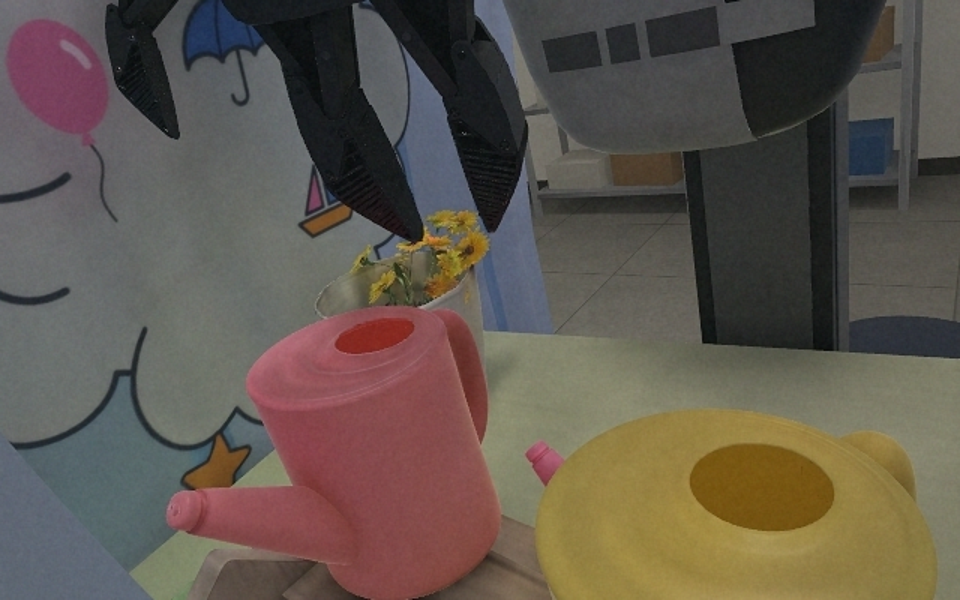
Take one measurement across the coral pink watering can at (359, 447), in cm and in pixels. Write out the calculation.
Real size ≈ 12.7 cm
Opposite edges: (318, 561), (410, 306)
Apparent size = √((410 − 318)² + (561 − 306)²) = 271 px
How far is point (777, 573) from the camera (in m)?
0.154
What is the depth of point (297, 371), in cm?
30.5
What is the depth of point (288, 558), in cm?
34.3
